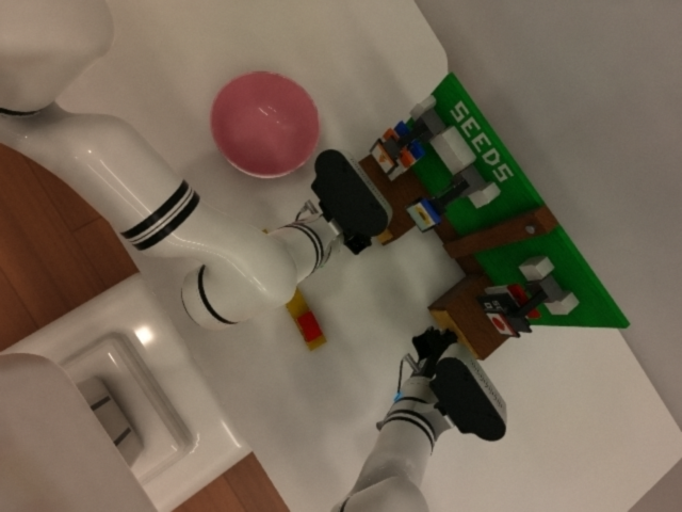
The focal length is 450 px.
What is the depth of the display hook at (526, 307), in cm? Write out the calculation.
Physical size ~ 8.7 cm
Opposite edges: (496, 328), (559, 286)
Size in pixels = sqrt((559 - 496)**2 + (328 - 286)**2) = 76 px
Depth = focal length * physical size / size in pixels = 450 * 8.7 / 76 = 51.5 cm
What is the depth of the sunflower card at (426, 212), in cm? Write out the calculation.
Physical size ~ 2.9 cm
Opposite edges: (419, 202), (434, 223)
Size in pixels = sqrt((434 - 419)**2 + (223 - 202)**2) = 26 px
Depth = focal length * physical size / size in pixels = 450 * 2.9 / 26 = 50.2 cm
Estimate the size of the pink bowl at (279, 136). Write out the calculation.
Physical size ~ 14.9 cm
Opposite edges: (225, 84), (304, 163)
Size in pixels = sqrt((304 - 225)**2 + (163 - 84)**2) = 112 px
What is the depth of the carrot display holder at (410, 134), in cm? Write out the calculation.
Physical size ~ 8.7 cm
Opposite edges: (377, 162), (436, 113)
Size in pixels = sqrt((436 - 377)**2 + (162 - 113)**2) = 77 px
Depth = focal length * physical size / size in pixels = 450 * 8.7 / 77 = 50.8 cm
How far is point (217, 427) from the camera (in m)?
1.022
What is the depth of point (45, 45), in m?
0.230
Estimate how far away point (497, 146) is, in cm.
48.8
